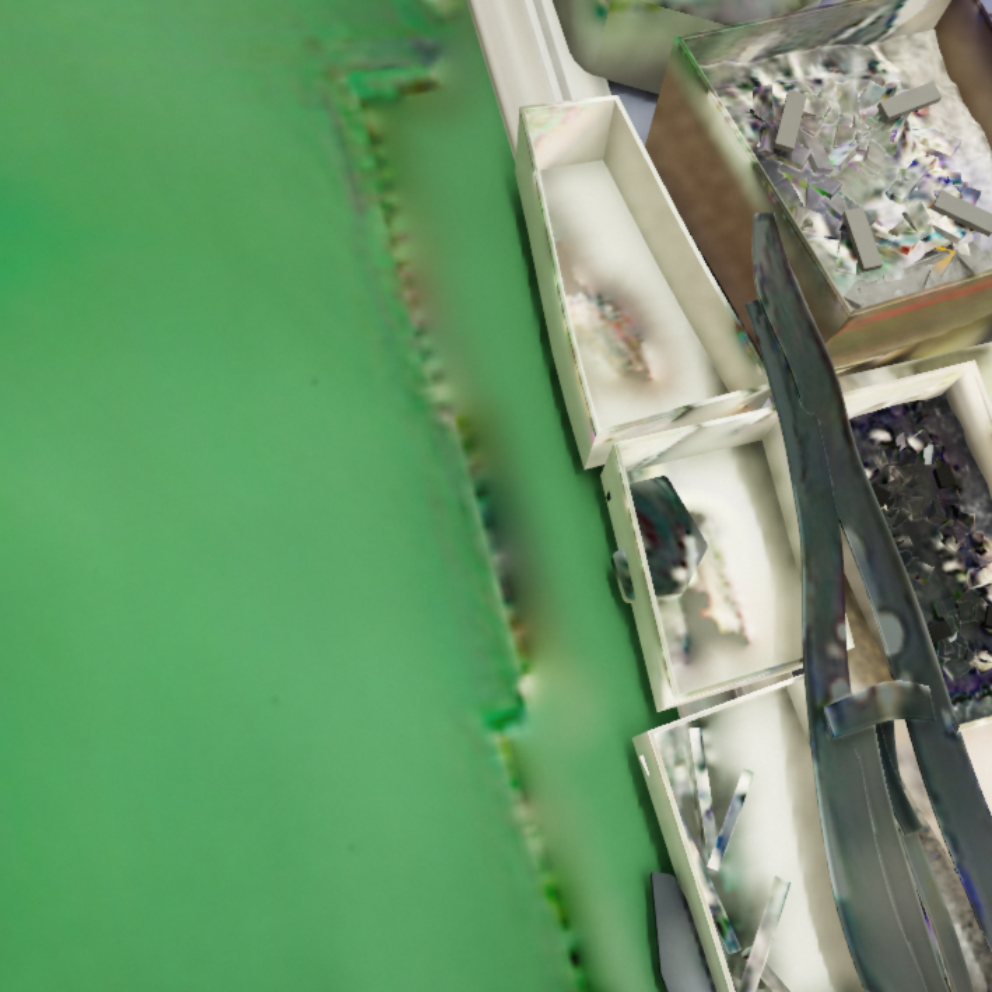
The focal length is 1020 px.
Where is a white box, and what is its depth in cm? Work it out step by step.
Pixel: (665, 364)
Edge pixels: (540, 291), (696, 247)
Span in the image = √((696 - 540)² + (291 - 247)²) = 162 px
True span ≈ 7.1 cm
Distance from the camera = focal length · true span / span in the image = 1020 · 7.1 / 162 = 44.7 cm
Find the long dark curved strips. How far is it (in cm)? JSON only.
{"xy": [896, 989], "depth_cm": 38.4}
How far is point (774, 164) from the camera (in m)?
0.422
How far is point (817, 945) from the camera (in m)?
0.422
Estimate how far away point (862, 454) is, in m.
0.454
